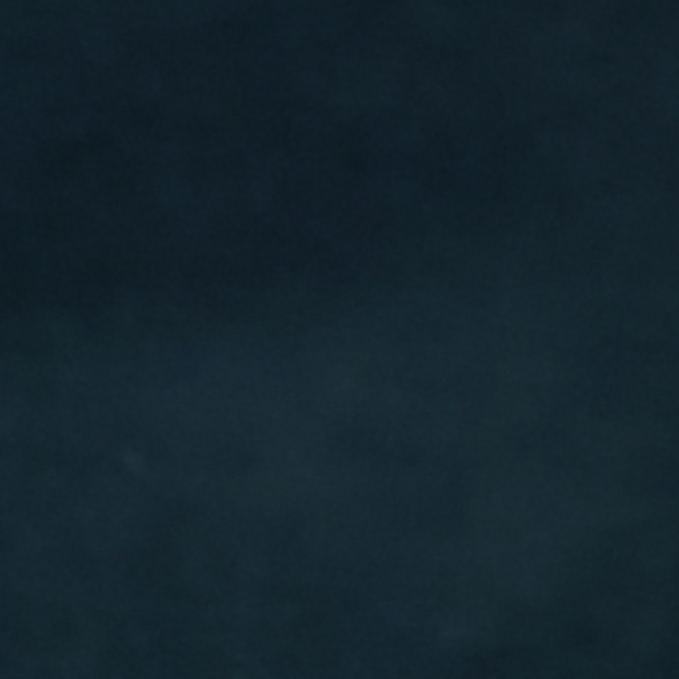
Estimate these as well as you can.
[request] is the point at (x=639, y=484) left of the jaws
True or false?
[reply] False
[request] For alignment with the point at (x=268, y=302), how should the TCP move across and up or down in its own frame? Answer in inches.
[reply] 1.1 in to the right, then 4.0 in down
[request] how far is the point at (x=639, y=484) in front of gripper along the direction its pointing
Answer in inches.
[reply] Roughly 10.6 in
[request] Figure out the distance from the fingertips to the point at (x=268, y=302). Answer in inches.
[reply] Roughly 11.6 in
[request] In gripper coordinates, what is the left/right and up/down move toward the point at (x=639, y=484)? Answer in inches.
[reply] 5.4 in to the right, then 6.2 in down
